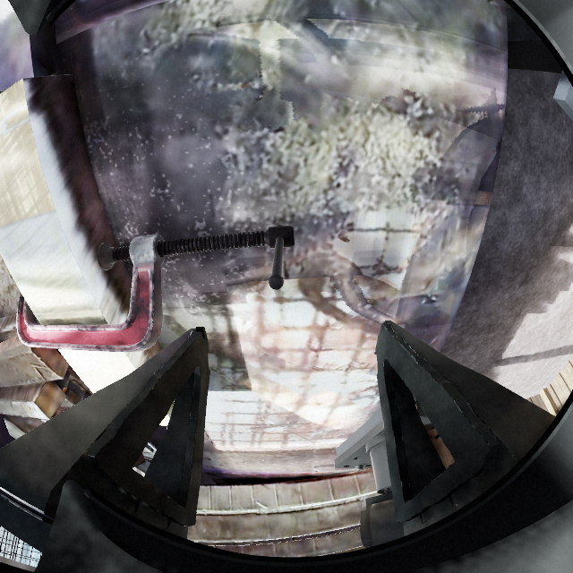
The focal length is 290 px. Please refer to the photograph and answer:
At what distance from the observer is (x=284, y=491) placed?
424 millimetres

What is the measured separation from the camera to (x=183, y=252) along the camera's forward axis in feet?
0.51

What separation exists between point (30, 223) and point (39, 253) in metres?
0.02

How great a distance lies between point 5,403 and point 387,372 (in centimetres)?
39.3

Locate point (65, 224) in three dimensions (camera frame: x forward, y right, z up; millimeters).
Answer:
(122, -118, 33)

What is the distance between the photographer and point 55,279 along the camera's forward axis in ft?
0.45

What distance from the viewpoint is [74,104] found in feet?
0.37

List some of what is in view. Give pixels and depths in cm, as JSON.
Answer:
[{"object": "red clamp", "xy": [149, 317], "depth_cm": 14.6}]

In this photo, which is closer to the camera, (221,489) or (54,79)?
(54,79)

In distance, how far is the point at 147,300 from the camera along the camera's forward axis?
15.1 cm

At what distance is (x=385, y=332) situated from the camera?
0.09 metres

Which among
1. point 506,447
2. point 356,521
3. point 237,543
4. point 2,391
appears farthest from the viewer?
point 356,521

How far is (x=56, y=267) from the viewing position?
133 mm

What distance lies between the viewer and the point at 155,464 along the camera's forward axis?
2.90 inches

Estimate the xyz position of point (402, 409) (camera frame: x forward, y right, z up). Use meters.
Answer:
(0.082, 0.037, -0.039)

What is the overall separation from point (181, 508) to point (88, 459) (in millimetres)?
43

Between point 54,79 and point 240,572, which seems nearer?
point 240,572

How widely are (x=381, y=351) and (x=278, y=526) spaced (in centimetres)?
49.3
